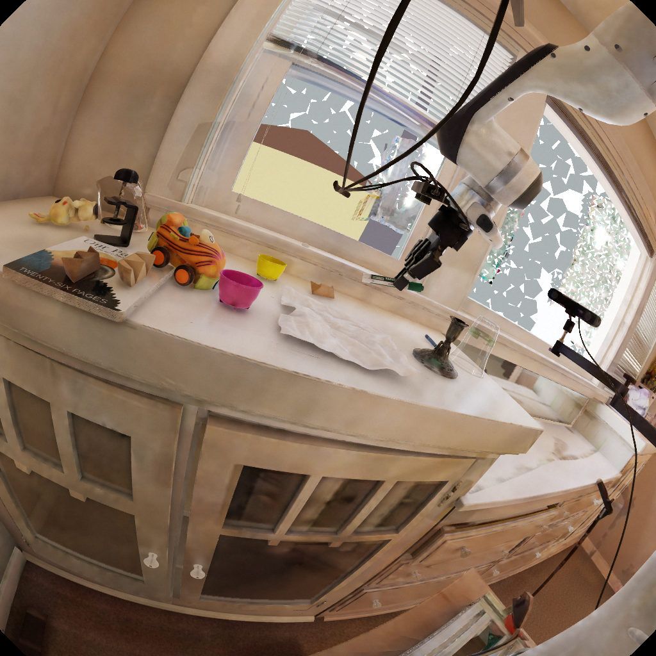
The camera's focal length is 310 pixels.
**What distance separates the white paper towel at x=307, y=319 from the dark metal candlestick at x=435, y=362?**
0.235 meters.

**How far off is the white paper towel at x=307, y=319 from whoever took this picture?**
0.407 meters.

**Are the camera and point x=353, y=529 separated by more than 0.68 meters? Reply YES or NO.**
NO.

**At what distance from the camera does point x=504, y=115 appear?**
0.619 meters.

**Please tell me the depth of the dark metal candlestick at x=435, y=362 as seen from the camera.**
0.493 meters.

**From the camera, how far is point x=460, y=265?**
0.785 meters.

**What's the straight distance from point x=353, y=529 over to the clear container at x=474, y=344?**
0.432 meters.

